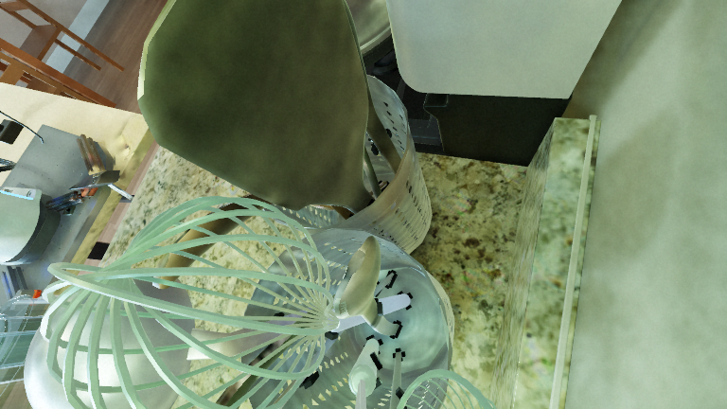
Input: How far would I have to move to get from the utensil near (347,295) to the whisk near (120,286) in a straight line? Use cm. Reply in plain English.
Output: The direct distance between the utensil near (347,295) and the whisk near (120,286) works out to 6.0 centimetres.
Input: i need the depth for the whisk near (120,286)
Use cm. Reply in plain English.
Output: The camera sees the whisk near (120,286) at a depth of 6.6 centimetres.
Input: the depth at the dark spatula near (271,80)? Use cm. Reply in plain English.
Output: The z-distance from the camera to the dark spatula near (271,80) is 7.9 centimetres.
Input: What is the Euclidean distance between the dark spatula near (271,80) and point (467,401)? Use cm. Reply in plain English.
Output: The real-world distance between the dark spatula near (271,80) and point (467,401) is approximately 32.2 centimetres.
Input: Distance of point (432,335) relative to point (156,258)? Use cm. Reply in plain English.
Output: Going straight from point (156,258) to point (432,335) covers 44.0 centimetres.
Input: What's the length of the vector from point (381,357) to point (481,401)? Use cm. Reply in plain English.
Output: distance from point (381,357) to point (481,401) is roughly 25.1 centimetres
